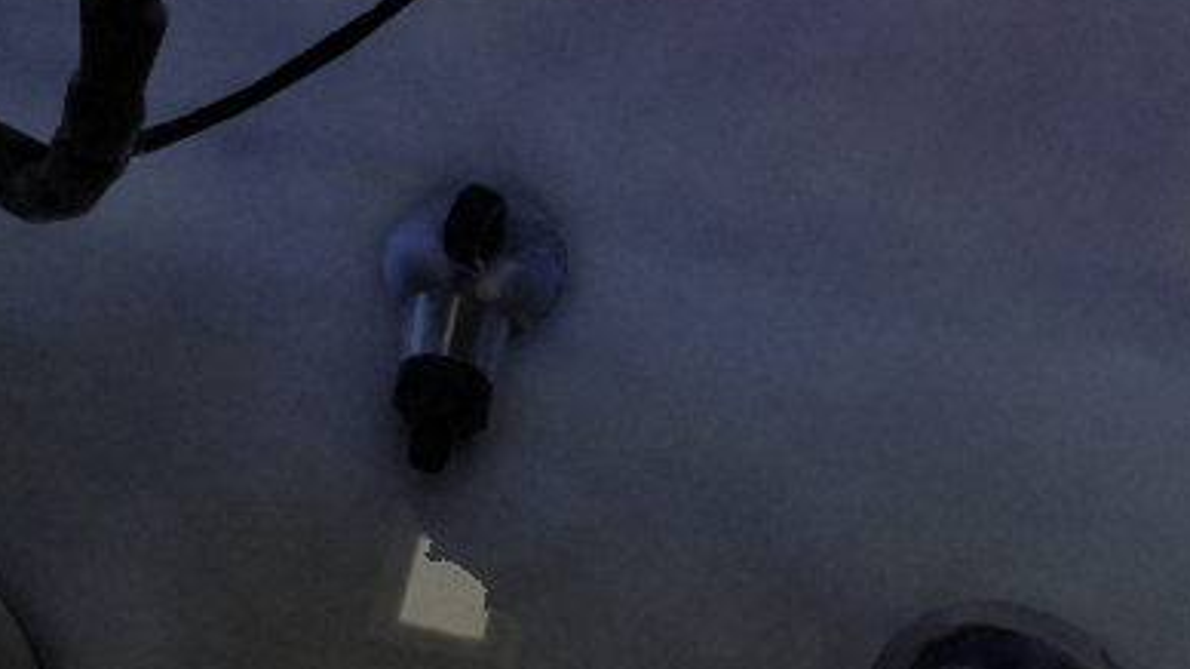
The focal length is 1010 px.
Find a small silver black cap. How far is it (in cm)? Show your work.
Pixel: (443, 415)
Endpoints: (431, 475), (461, 292)
Apparent size = sqrt((461 - 431)^2 + (475 - 292)^2) = 185 px
True size ≈ 6.8 cm
Distance from the camera = focal length * true size / apparent size = 1010 * 6.8 / 185 = 37.1 cm
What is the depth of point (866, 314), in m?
0.425
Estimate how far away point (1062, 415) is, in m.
0.408
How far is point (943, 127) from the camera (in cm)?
38.0
